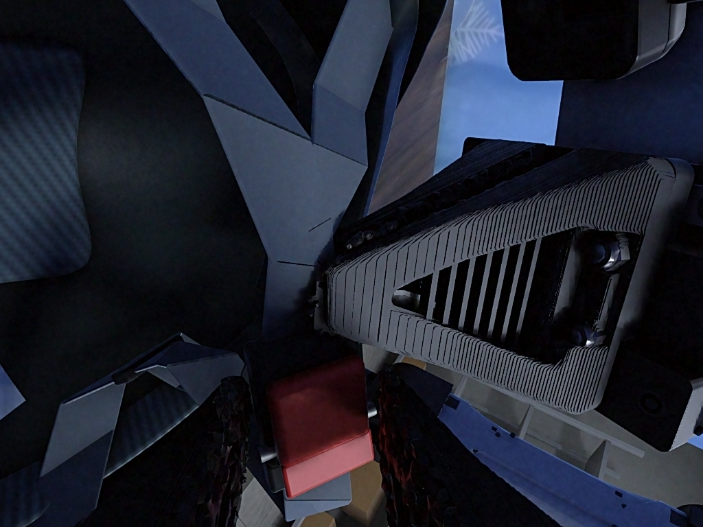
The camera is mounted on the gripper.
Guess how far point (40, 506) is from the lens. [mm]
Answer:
132 millimetres
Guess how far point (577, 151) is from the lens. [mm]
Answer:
109 millimetres
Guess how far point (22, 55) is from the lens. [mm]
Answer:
139 millimetres
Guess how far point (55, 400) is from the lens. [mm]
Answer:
163 millimetres
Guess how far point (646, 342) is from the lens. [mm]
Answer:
112 millimetres
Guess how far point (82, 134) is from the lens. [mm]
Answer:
170 millimetres
